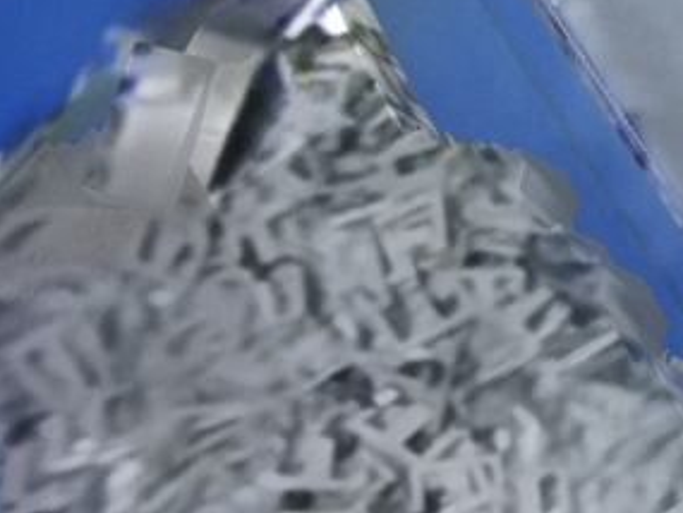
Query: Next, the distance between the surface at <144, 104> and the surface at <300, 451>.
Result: ~0.4 ft
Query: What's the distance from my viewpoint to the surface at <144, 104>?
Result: 5.2 ft.
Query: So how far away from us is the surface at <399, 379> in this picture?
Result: The depth is 5.0 ft.
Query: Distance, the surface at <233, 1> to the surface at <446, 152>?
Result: The distance is about 0.3 ft.
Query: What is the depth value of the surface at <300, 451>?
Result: Maybe 5.0 ft.
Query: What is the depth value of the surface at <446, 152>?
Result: It's 5.1 ft away.
